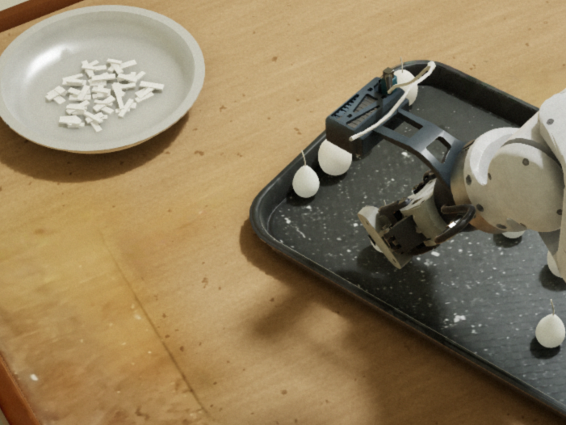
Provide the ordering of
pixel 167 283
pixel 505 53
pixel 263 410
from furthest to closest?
pixel 505 53
pixel 167 283
pixel 263 410

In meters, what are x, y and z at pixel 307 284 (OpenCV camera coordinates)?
(0.021, 0.063, 1.285)

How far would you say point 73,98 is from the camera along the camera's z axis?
1442 millimetres

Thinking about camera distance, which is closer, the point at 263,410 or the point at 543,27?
the point at 263,410

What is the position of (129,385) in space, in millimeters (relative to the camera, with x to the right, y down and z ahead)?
(-129, 145, 1218)

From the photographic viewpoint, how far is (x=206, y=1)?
154.9 centimetres

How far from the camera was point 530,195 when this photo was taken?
102.8 cm

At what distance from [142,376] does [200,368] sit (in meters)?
0.049

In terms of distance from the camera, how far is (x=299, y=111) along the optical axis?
143.1 cm

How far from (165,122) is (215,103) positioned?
80mm

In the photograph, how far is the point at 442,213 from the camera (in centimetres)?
116.1

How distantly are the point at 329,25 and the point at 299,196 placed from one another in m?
0.248

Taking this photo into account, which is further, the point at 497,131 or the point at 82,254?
the point at 82,254

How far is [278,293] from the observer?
127.9 centimetres

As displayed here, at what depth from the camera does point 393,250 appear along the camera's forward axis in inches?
47.29

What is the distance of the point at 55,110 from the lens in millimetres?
1435

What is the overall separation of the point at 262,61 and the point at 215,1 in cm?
11.0
